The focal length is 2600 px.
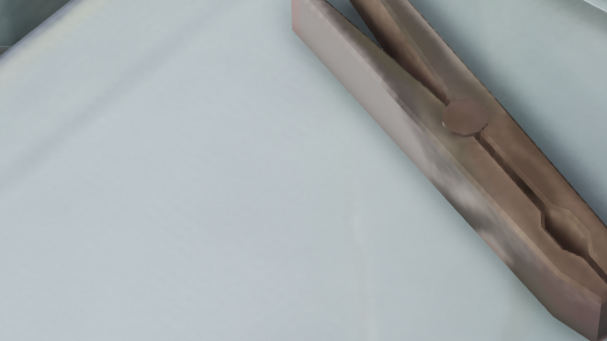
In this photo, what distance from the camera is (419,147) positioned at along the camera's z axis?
13.04 inches

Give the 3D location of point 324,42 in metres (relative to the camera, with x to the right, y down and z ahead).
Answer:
(0.003, -0.017, 0.342)

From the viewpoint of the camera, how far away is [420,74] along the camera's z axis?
1.107ft

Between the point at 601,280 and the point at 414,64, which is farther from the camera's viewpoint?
the point at 414,64

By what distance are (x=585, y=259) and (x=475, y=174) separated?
0.060 ft

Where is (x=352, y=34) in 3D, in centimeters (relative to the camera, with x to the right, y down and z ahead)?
(0.6, -1.8, 33.7)

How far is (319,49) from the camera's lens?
1.132 ft

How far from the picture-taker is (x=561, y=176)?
322 millimetres

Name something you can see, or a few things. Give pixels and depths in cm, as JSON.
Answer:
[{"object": "wooden clothes peg", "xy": [479, 133], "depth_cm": 32.6}]

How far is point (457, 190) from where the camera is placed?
0.33 meters

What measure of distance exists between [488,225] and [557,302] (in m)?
0.01

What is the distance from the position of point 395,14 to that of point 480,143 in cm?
2.4

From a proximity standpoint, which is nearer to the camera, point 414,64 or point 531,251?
point 531,251

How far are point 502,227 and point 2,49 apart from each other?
0.15 metres

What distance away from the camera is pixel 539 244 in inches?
12.43

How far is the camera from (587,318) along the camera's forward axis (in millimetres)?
315

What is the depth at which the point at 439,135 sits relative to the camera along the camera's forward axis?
32.7 centimetres
